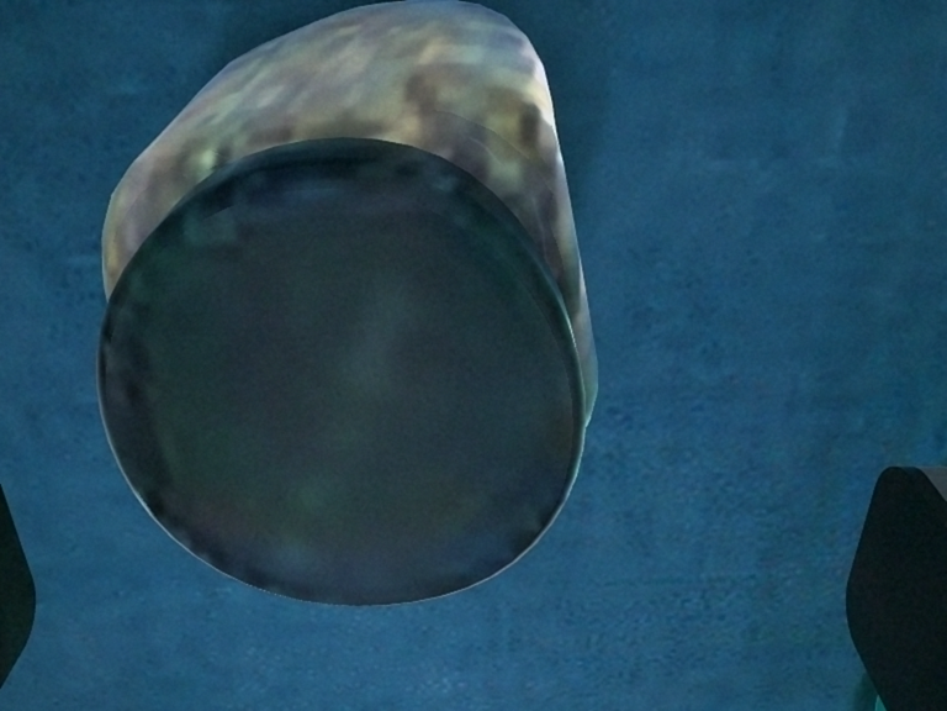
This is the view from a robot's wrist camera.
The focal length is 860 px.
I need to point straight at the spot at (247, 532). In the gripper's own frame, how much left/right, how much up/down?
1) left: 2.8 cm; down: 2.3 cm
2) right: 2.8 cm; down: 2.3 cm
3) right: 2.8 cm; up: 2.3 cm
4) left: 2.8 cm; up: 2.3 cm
1

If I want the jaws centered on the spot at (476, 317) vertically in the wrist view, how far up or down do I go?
Up: 1.0 cm

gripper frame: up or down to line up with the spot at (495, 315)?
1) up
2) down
1

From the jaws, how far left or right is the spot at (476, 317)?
Right: 0.4 cm

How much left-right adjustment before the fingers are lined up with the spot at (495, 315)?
Right: 0.6 cm

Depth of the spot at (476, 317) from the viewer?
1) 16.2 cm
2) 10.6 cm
2

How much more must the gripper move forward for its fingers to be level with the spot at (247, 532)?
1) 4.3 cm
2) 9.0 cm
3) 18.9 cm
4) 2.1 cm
4

